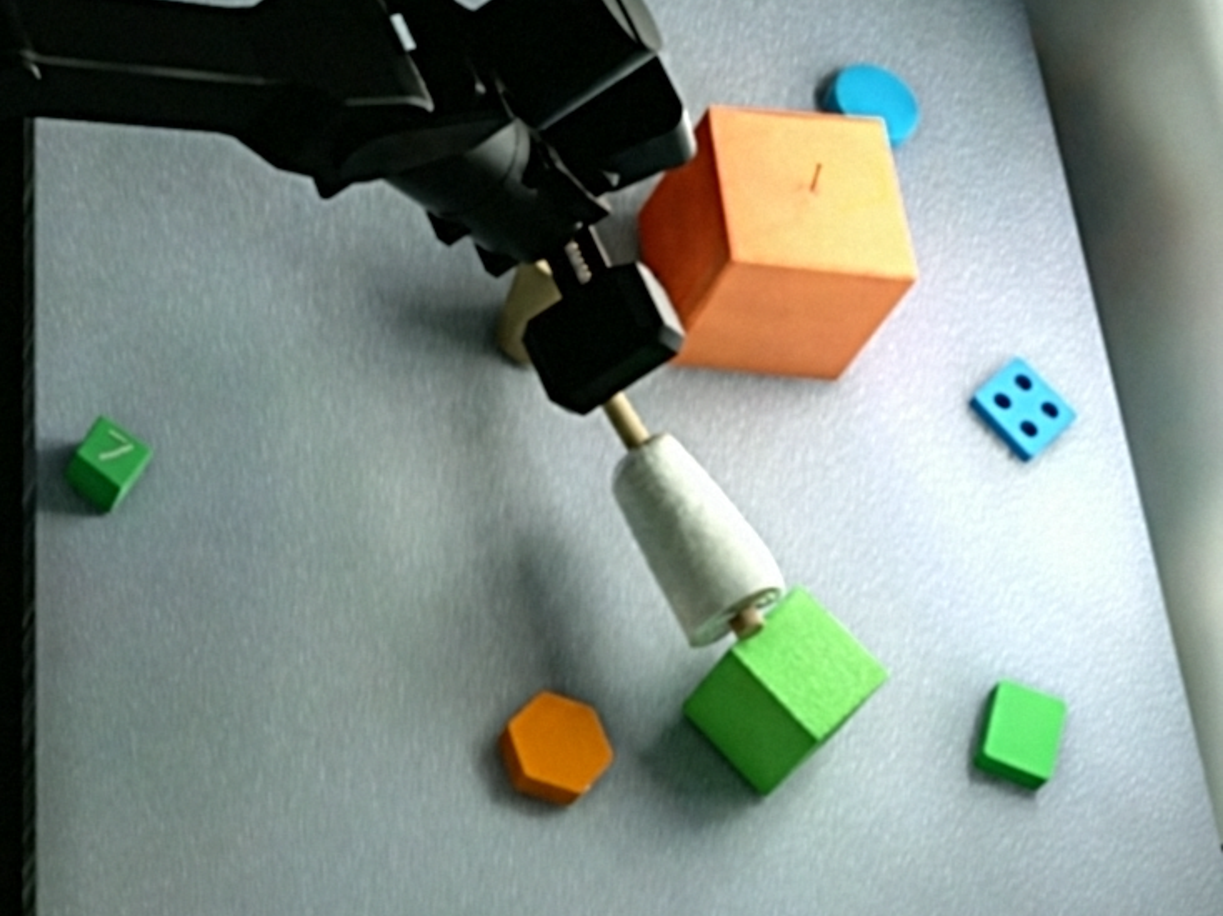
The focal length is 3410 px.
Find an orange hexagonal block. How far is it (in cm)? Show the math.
Location: (549, 748)
Edges: (518, 713), (589, 784)
Span in the image = sqrt((589 - 518)^2 + (784 - 713)^2) = 100 px
Real span ≈ 4.6 cm
Depth = focal length * real span / span in the image = 3410 * 4.6 / 100 = 156.9 cm
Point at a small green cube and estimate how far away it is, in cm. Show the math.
Location: (112, 457)
Edges: (84, 494), (128, 433)
Span in the image = sqrt((128 - 84)^2 + (494 - 433)^2) = 75 px
Real span ≈ 3.5 cm
Depth = focal length * real span / span in the image = 3410 * 3.5 / 75 = 159.1 cm
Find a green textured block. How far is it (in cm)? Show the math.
Location: (812, 687)
Edges: (722, 750), (844, 628)
Span in the image = sqrt((844 - 722)^2 + (750 - 628)^2) = 173 px
Real span ≈ 8.2 cm
Depth = focal length * real span / span in the image = 3410 * 8.2 / 173 = 161.6 cm
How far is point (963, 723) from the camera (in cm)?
167.7
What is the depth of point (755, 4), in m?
1.929
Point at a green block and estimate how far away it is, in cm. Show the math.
Location: (1017, 748)
Edges: (1008, 781), (1030, 689)
Span in the image = sqrt((1030 - 1008)^2 + (781 - 689)^2) = 95 px
Real span ≈ 4.8 cm
Depth = focal length * real span / span in the image = 3410 * 4.8 / 95 = 172.3 cm
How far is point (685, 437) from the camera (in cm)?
172.7
